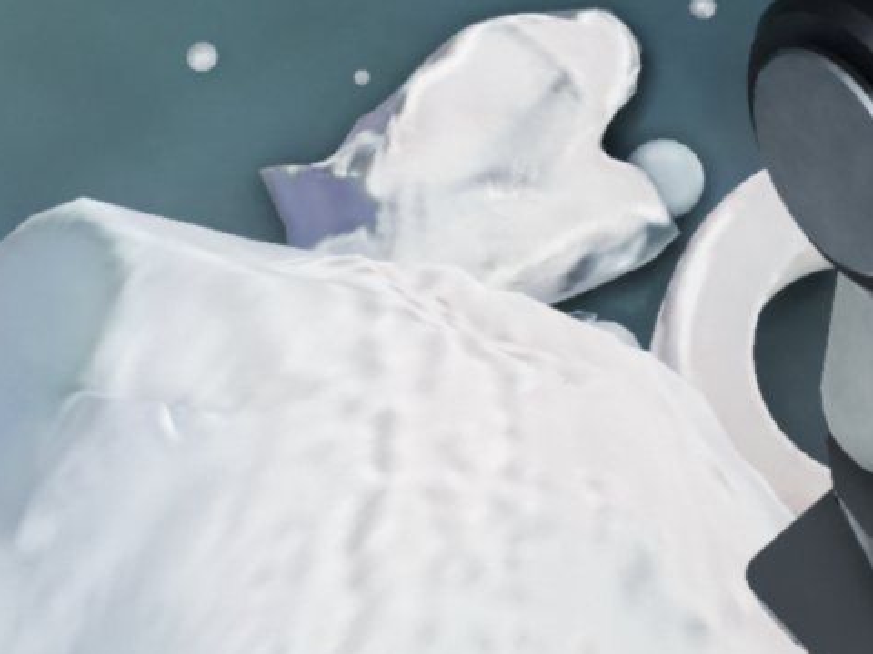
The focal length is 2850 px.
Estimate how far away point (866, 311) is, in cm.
60.8
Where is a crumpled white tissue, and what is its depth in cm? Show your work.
Position in the image: (473, 200)
Opposite edges: (278, 210), (601, 144)
Apparent span = √((601 − 278)² + (210 − 144)²) = 330 px
Actual span ≈ 10.3 cm
Depth = focal length × actual span ÷ apparent span = 2850 × 10.3 ÷ 330 = 89.0 cm
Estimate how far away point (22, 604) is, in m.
0.719
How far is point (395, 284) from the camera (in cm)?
74.0
